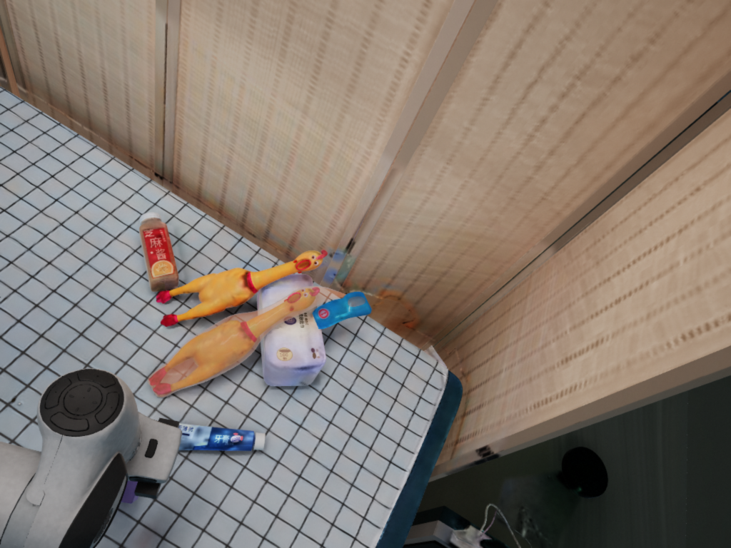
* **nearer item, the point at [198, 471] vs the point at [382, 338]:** The point at [198, 471]
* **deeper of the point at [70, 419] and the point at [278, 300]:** The point at [278, 300]
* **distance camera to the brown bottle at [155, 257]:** 96.3 cm
